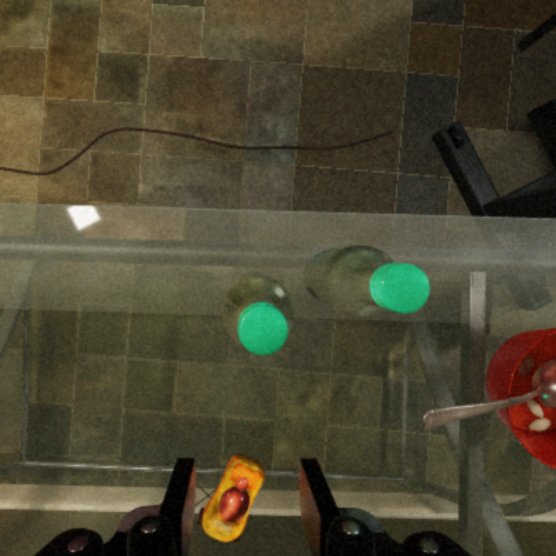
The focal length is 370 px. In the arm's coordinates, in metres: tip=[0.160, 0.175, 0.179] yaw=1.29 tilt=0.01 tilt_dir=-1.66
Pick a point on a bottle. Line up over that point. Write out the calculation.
Bottle: at (253, 308)
Spot straight below the gripper: (245, 354)
Error right in the picture ≈ 0.003 m
Error up in the picture ≈ 0.064 m
Picture right, in the arm's axes = (cos(yaw), sin(yaw)) = (cos(1.29), sin(1.29)) = (0.277, 0.961)
Picture up, in the arm's axes = (-sin(yaw), cos(yaw)) = (-0.961, 0.277)
Move = error right · picture right + error up · picture up = 0.003 · (0.277, 0.961) + 0.064 · (-0.961, 0.277) = (-0.061, 0.021) m
Target = tip + move = (0.160, 0.175) + (-0.061, 0.021) = (0.099, 0.196) m
Distance to move = √((-0.061)² + 0.021²) = 0.065 m
Already lined up (within 0.02 m)? 0.065 ≥ 0.02, so no
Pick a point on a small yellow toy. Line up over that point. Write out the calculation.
Small yellow toy: at (232, 522)
Spot straight below the gripper: (245, 354)
Error right in the picture ≈ -0.012 m
Error up in the picture ≈ -0.142 m
Picture right, in the arm's axes = (cos(yaw), sin(yaw)) = (cos(1.29), sin(1.29)) = (0.277, 0.961)
Picture up, in the arm's axes = (-sin(yaw), cos(yaw)) = (-0.961, 0.277)
Move = error right · picture right + error up · picture up = -0.012 · (0.277, 0.961) + (-0.142) · (-0.961, 0.277) = (0.133, -0.051) m
Target = tip + move = (0.160, 0.175) + (0.133, -0.051) = (0.293, 0.124) m
Distance to move = √(0.133² + (-0.051)²) = 0.142 m
Already lined up (within 0.02 m)? 0.142 ≥ 0.02, so no
